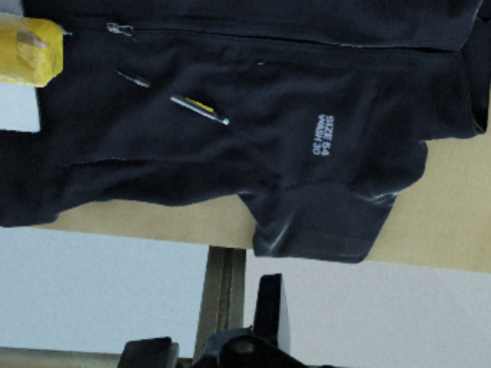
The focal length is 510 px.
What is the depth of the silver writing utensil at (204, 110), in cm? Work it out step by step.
Actual size: about 7.1 cm
Edges: (173, 96), (228, 121)
Apparent size = sqrt((228 - 173)^2 + (121 - 96)^2) = 60 px
Distance = focal length * actual size / apparent size = 510 * 7.1 / 60 = 60.4 cm
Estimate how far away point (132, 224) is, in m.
0.73
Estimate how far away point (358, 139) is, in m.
0.66
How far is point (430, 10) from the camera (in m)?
0.57
